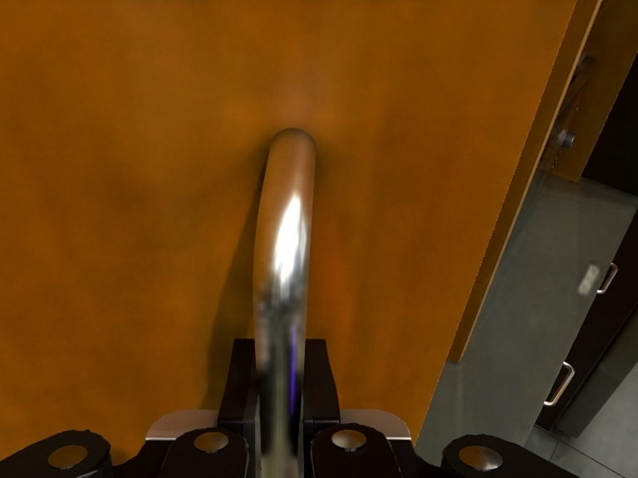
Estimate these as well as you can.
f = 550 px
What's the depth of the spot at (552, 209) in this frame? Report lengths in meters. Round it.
1.10 m.
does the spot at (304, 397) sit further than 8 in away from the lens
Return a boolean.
False
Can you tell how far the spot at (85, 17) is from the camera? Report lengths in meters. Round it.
0.09 m.
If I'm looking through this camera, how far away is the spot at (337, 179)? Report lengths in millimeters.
107 mm.
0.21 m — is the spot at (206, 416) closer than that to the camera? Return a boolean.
True
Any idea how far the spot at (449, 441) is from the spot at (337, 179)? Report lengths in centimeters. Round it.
69 cm.
